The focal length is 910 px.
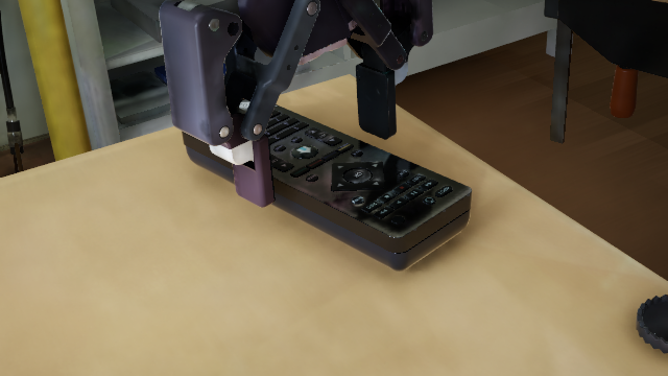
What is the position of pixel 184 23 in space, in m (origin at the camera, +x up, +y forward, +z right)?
(0.065, 0.359, -0.059)

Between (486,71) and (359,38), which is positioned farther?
(486,71)

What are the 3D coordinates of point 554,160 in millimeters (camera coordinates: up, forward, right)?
(59, 1938, 472)

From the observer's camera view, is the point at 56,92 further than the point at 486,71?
No

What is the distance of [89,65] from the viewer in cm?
169.0

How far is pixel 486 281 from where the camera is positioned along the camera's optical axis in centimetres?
40.2

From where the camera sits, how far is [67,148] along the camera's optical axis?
4.981 feet

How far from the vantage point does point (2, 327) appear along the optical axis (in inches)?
15.55

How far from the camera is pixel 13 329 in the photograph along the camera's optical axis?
39.3 centimetres

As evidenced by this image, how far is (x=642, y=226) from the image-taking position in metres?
1.713

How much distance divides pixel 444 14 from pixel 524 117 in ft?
1.101

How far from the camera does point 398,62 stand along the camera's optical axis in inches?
17.69

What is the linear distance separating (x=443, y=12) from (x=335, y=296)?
6.305 ft

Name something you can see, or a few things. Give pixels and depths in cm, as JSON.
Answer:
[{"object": "thin pole", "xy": [18, 138], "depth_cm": 193.5}, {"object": "black remote control", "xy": [410, 214], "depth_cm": 40.4}, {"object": "barrier post", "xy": [62, 102], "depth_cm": 147.5}]

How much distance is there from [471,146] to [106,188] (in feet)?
5.184

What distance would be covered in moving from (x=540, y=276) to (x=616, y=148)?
165.0 centimetres

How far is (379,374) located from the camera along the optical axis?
0.356 m
